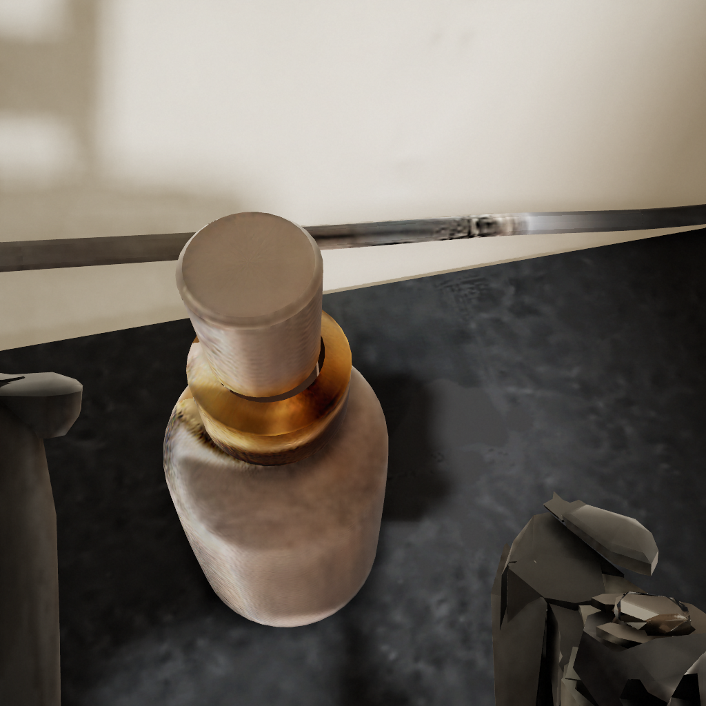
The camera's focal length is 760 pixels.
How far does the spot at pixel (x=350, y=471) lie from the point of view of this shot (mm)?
~105 millimeters

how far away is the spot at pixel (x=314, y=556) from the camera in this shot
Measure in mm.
~111 millimeters

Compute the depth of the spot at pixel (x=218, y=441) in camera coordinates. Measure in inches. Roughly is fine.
~4 inches

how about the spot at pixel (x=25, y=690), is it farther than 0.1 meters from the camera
no

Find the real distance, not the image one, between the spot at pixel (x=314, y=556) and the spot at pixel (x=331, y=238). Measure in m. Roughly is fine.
~0.07 meters

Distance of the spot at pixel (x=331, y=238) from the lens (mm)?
~161 millimeters

